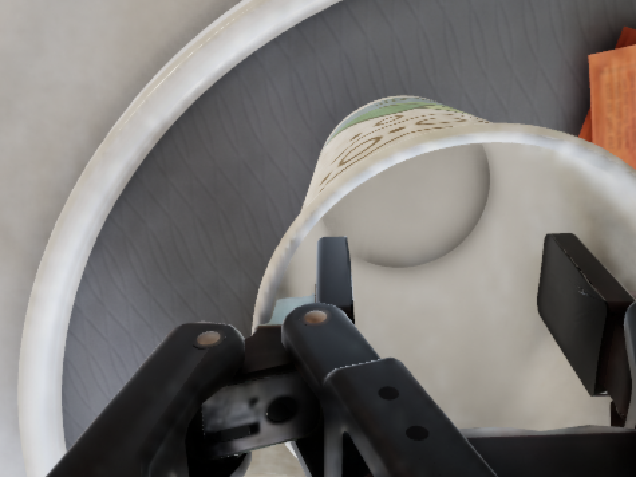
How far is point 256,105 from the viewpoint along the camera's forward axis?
271 mm

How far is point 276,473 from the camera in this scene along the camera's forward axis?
20.1 centimetres

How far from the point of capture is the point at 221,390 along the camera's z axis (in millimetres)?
116

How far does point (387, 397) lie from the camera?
96 millimetres

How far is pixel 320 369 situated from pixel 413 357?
0.315ft

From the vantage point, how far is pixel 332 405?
4.03 inches

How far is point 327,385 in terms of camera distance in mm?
104

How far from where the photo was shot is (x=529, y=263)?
202mm

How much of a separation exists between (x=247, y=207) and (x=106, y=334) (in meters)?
0.085

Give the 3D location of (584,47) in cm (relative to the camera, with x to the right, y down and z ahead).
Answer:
(10.2, -7.3, 26.6)

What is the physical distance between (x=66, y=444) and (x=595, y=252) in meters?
0.256

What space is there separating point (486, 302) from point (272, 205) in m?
0.107

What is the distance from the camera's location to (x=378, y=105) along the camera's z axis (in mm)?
215

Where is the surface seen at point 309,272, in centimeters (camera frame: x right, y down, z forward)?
(-0.2, 1.0, 19.9)

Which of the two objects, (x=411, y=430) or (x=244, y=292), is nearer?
(x=411, y=430)

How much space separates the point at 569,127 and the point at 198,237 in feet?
0.514

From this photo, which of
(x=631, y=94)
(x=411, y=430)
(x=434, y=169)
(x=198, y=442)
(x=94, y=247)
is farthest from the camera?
(x=94, y=247)

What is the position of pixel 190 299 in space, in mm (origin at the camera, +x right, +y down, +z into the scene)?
(-54, 26, 300)

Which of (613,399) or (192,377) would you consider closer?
(192,377)

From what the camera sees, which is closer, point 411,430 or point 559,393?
point 411,430

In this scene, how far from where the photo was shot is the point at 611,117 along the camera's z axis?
0.265 m

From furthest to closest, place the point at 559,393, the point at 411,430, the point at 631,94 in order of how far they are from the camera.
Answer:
the point at 631,94
the point at 559,393
the point at 411,430

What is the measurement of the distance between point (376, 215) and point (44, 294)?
0.141 meters
